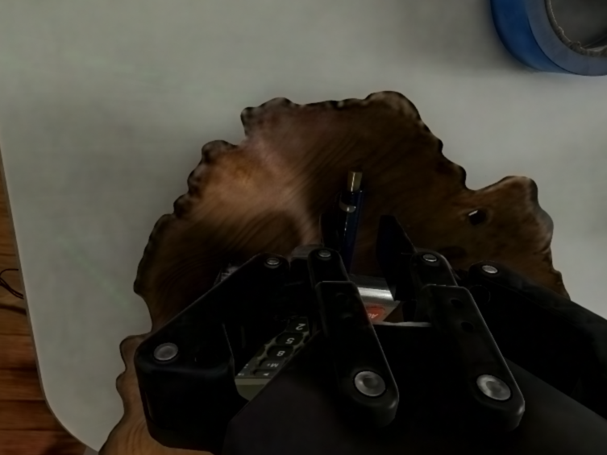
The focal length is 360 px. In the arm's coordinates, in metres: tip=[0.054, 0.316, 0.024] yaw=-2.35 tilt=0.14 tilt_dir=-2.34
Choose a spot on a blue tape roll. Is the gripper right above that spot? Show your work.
Blue tape roll: pixel (541, 49)
Spot straight below the gripper: (350, 223)
Error right in the image ≈ 0.085 m
Error up in the image ≈ 0.081 m
Image right, in the arm's axes = (cos(yaw), sin(yaw)) = (cos(-2.35), sin(-2.35)) = (-0.703, -0.711)
Image up, in the arm's axes = (-sin(yaw), cos(yaw)) = (0.711, -0.703)
Move = error right × image right + error up × image up = 0.085 × (-0.703, -0.711) + 0.081 × (0.711, -0.703) = (-0.002, -0.117) m
Target = tip + move = (0.054, 0.316) + (-0.002, -0.117) = (0.052, 0.199) m
Length of the move = √((-0.002)² + (-0.117)²) = 0.117 m
Lined up (within 0.02 m)? 0.117 ≥ 0.02, so no
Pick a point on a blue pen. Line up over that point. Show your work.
Blue pen: pixel (351, 205)
Spot straight below the gripper: (350, 223)
Error right in the image ≈ -0.001 m
Error up in the image ≈ 0.011 m
Image right, in the arm's axes = (cos(yaw), sin(yaw)) = (cos(-2.35), sin(-2.35)) = (-0.703, -0.711)
Image up, in the arm's axes = (-sin(yaw), cos(yaw)) = (0.711, -0.703)
Move = error right × image right + error up × image up = -0.001 × (-0.703, -0.711) + 0.011 × (0.711, -0.703) = (0.009, -0.007) m
Target = tip + move = (0.054, 0.316) + (0.009, -0.007) = (0.063, 0.309) m
Length of the move = √(0.009² + (-0.007)²) = 0.011 m
Lined up to begin with (within 0.02 m)? 0.011 < 0.02, so yes
